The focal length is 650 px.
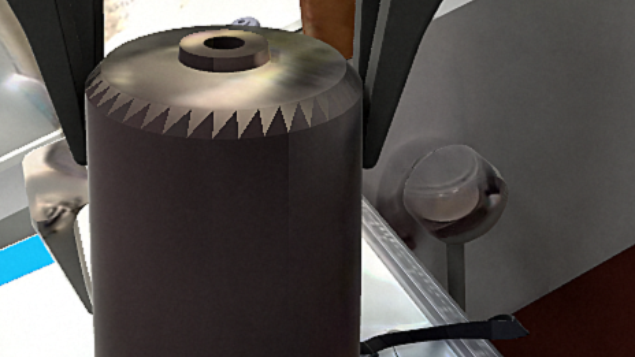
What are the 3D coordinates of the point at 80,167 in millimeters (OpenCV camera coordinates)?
(-170, -8, 447)

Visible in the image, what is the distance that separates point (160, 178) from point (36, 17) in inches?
1.57

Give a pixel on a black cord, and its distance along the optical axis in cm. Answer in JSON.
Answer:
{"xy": [465, 331], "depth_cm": 54.0}

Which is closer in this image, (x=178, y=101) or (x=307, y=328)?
(x=178, y=101)

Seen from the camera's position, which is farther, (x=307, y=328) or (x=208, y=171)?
(x=307, y=328)

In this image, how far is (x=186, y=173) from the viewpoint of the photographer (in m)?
0.118

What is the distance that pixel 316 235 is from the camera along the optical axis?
13.3 cm

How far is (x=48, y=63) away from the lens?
0.126 m

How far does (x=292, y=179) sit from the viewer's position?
0.124 meters

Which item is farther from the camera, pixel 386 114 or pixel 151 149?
pixel 386 114

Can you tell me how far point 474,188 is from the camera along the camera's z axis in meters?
0.922

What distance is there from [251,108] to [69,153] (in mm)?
384

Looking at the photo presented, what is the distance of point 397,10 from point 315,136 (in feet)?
0.095

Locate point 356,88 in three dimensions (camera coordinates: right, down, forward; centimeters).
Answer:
(0.7, -1.9, 13.7)

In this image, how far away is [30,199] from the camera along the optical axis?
1.415 feet

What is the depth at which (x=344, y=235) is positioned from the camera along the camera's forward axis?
0.142 m

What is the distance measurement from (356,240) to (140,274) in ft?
0.161

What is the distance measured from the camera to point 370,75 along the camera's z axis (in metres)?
0.140
